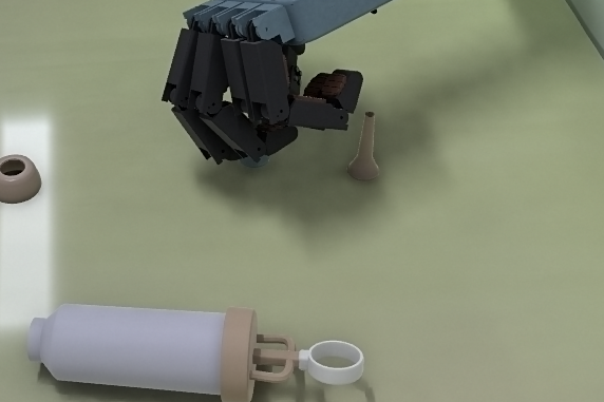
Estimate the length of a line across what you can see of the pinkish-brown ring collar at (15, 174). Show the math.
Real size ~ 3.7 cm
Edges: (15, 154), (15, 203)
Size in the image = 203 - 154 = 49 px
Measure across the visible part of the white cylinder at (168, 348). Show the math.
Real size ~ 19.4 cm
Edges: (28, 336), (362, 366)
Size in the image = sqrt((362 - 28)**2 + (366 - 336)**2) = 335 px
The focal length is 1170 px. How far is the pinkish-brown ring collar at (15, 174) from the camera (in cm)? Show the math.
Distance = focal length * real size / size in the image = 1170 * 3.7 / 49 = 88.3 cm
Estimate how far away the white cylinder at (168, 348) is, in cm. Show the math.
Distance = focal length * real size / size in the image = 1170 * 19.4 / 335 = 67.8 cm
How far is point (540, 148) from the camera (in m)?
0.857
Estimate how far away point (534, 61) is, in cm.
94.0
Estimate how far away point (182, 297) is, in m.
0.749
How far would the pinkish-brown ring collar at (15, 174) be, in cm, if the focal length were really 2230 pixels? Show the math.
Distance = focal length * real size / size in the image = 2230 * 3.7 / 49 = 168.4 cm
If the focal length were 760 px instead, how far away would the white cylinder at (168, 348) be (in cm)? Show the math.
Distance = focal length * real size / size in the image = 760 * 19.4 / 335 = 44.0 cm
